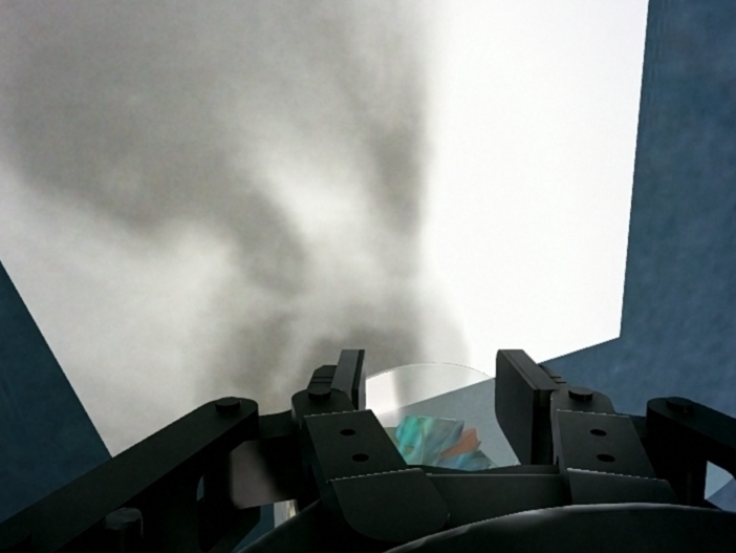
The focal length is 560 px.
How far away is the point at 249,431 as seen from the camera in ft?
0.36

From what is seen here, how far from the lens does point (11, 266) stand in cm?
17.7

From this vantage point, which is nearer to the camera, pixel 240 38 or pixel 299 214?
pixel 240 38

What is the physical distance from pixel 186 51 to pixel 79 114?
0.04 metres

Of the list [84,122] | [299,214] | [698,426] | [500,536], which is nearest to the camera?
[500,536]

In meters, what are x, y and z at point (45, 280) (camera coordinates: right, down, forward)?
(-0.104, 0.001, 0.182)

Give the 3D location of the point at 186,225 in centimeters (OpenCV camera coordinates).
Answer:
(-6.0, -1.7, 18.5)

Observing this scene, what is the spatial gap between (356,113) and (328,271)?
58 mm

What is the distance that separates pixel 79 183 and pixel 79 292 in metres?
0.04

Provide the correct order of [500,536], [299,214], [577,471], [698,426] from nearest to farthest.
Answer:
1. [500,536]
2. [577,471]
3. [698,426]
4. [299,214]

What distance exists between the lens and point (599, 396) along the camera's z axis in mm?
119

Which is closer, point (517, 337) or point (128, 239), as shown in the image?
point (128, 239)

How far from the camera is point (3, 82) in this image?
0.15 meters

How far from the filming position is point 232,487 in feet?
0.36

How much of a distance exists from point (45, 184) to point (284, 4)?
89 millimetres

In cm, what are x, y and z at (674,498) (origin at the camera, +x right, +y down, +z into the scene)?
(3.6, 2.6, 6.5)

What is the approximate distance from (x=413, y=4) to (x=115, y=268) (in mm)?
128

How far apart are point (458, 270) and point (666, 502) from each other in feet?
0.53

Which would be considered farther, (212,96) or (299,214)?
(299,214)

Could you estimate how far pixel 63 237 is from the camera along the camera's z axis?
0.582ft

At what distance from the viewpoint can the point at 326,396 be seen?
0.386 ft

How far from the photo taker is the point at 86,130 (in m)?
0.17

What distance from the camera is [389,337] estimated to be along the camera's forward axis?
0.23 meters
